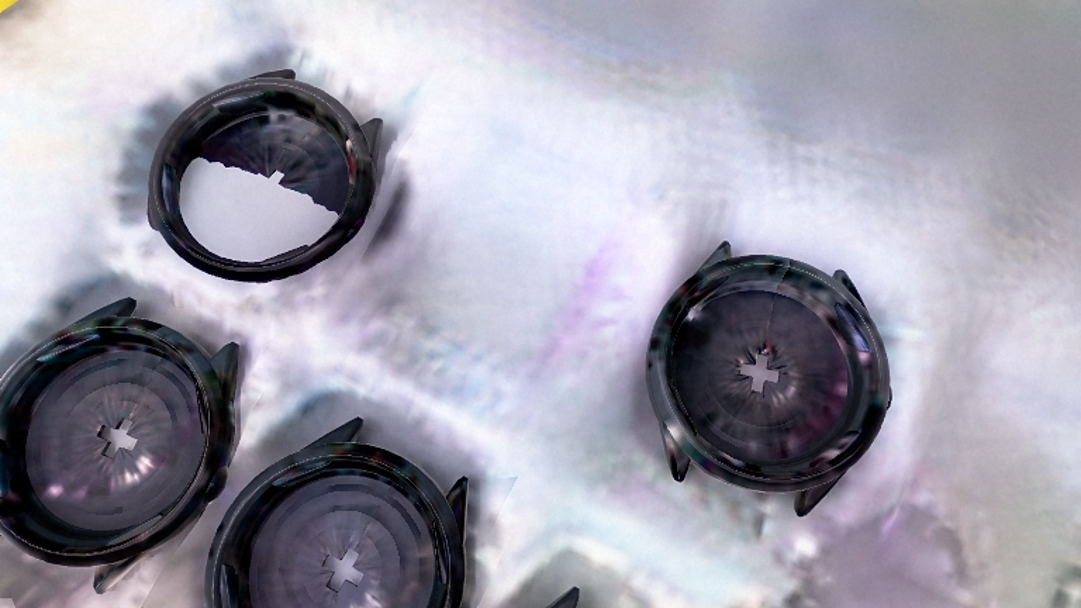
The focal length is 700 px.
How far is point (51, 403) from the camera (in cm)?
13.8
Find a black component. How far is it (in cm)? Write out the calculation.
Position in the image: (321, 165)
Edges: (168, 127), (357, 232)
Size in pixels = √((357 - 168)² + (232 - 127)²) = 216 px
Actual size ≈ 4.6 cm
Distance = focal length · actual size / size in pixels = 700 · 4.6 / 216 = 14.9 cm
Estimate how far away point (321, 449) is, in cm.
13.0
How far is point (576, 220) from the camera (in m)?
0.15
